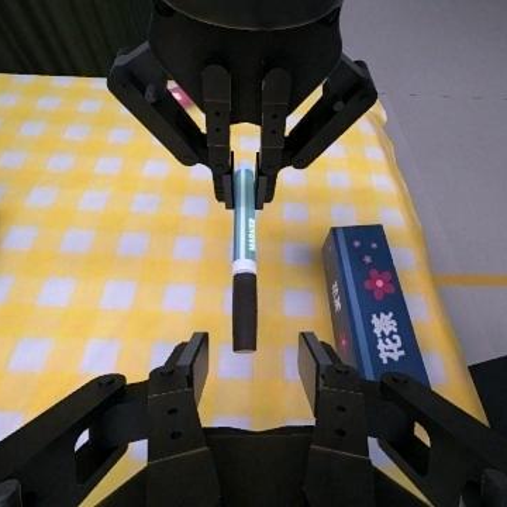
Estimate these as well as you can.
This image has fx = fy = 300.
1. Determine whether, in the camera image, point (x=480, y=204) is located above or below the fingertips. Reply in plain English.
Point (x=480, y=204) appears above the fingertips in the camera image.
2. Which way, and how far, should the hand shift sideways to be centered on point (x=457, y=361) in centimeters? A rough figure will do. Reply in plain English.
Relative to the jaws, the side-to-side position of point (x=457, y=361) is 18 cm to the right.
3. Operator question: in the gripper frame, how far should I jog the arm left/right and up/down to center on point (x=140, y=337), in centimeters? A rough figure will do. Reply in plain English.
To line the gripper up with point (x=140, y=337) in its own frame, it should move 10 cm to the left and 3 cm down.
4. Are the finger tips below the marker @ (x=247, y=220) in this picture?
Yes.
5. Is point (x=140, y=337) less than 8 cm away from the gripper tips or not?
No.
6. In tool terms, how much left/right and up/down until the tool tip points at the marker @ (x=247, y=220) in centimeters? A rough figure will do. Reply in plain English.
Getting the TCP in line with the marker @ (x=247, y=220) takes 0 cm to the left and 7 cm up.
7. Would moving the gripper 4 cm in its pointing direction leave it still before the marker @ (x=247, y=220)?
Yes.
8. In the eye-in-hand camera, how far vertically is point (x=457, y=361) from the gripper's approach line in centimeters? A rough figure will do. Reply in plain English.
The end-effector-frame vertical offset from the gripper line to point (x=457, y=361) comes out to 6 cm down.
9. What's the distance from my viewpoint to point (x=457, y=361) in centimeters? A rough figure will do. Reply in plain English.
The scene depth at point (x=457, y=361) is 26 cm.
